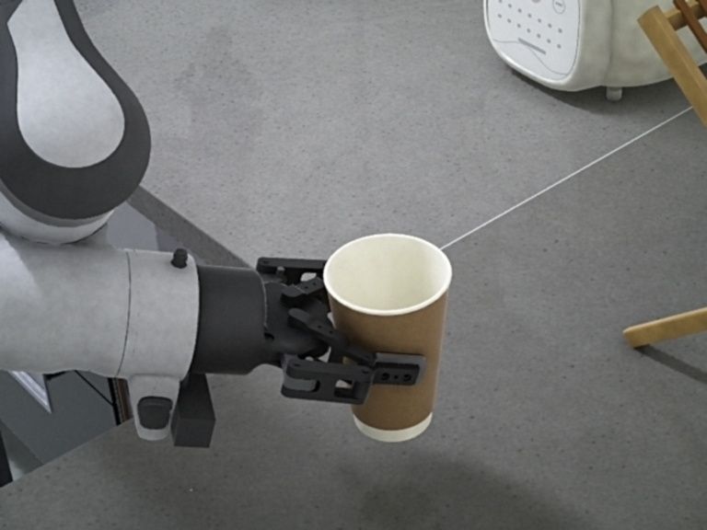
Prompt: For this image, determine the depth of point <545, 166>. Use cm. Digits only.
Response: 148

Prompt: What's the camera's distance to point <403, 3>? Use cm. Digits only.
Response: 180

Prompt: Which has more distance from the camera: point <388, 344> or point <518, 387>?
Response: point <518, 387>

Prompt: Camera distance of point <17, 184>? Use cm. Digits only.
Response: 89

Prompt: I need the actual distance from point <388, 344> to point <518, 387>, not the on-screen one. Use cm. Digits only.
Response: 22

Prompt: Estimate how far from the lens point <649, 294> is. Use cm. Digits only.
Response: 130

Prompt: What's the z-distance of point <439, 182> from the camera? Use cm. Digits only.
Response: 147

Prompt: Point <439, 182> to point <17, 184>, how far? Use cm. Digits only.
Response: 64

